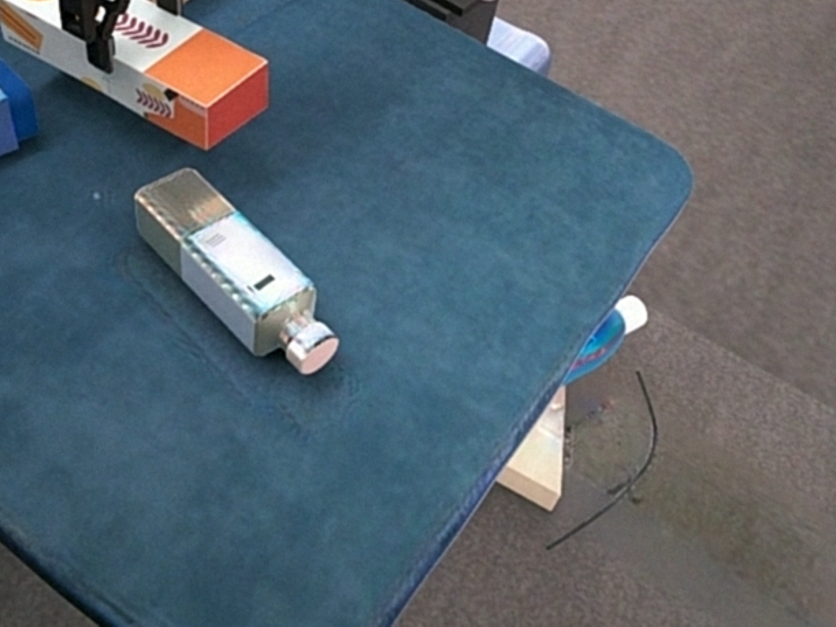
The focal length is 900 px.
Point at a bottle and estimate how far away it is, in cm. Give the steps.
Position in the image: (207, 242)
Edges: (192, 290), (257, 228)
Apparent size = sqrt((257 - 192)**2 + (290 - 228)**2) = 90 px
Actual size ~ 7.2 cm
Distance = focal length * actual size / apparent size = 900 * 7.2 / 90 = 72.0 cm
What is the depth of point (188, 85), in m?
0.747
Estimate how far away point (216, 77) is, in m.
0.761
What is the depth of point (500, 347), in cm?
76.0
